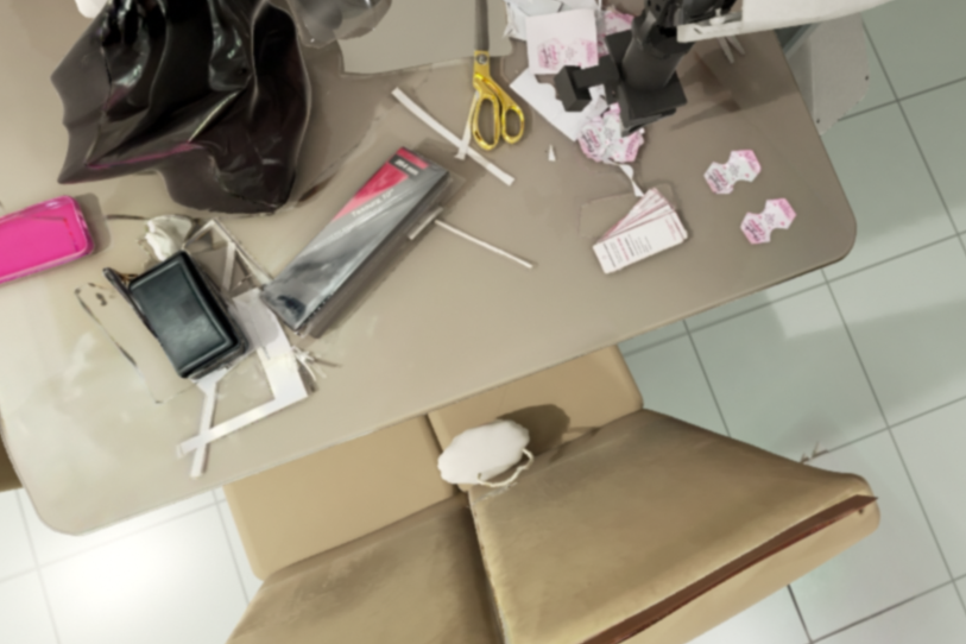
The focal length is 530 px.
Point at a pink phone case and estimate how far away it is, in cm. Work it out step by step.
Position in the image: (30, 251)
Edges: (11, 212), (32, 274)
Apparent size = sqrt((32 - 11)**2 + (274 - 212)**2) = 65 px
Actual size ~ 8.7 cm
Distance = focal length * actual size / apparent size = 530 * 8.7 / 65 = 70.9 cm
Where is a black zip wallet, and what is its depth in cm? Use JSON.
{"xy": [189, 319], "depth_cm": 65.2}
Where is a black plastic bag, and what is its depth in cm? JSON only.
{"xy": [197, 76], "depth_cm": 58.3}
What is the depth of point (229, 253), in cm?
69.6
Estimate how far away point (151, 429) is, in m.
0.67
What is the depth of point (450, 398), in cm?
69.7
